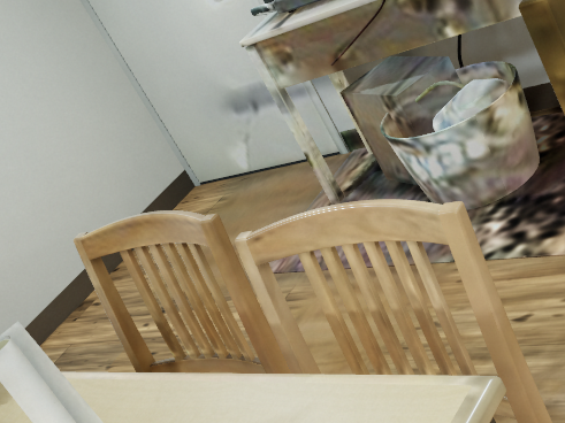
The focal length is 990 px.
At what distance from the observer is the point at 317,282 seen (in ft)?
5.533

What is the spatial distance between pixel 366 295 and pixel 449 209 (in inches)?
11.21

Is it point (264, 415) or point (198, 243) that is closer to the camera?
point (264, 415)

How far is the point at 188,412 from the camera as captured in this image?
59.09 inches

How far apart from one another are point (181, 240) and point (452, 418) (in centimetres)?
93.0

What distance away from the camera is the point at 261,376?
1481mm

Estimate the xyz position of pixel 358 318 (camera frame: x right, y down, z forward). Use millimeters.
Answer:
(129, 183, 1679)

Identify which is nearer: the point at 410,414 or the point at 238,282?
the point at 410,414

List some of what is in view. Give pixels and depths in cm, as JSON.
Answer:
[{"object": "wooden chair", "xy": [260, 243], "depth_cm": 169.5}]

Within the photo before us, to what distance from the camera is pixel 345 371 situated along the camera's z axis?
2.880 m

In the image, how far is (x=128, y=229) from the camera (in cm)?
209.3

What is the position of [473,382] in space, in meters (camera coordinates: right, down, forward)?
(0.235, 0.211, 1.214)

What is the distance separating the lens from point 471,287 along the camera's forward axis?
4.754ft

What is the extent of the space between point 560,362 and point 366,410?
4.265 ft

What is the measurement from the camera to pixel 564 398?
2.316 metres

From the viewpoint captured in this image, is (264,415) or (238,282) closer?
(264,415)

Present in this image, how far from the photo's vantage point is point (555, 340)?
2518 millimetres

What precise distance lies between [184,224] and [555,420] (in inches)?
39.08
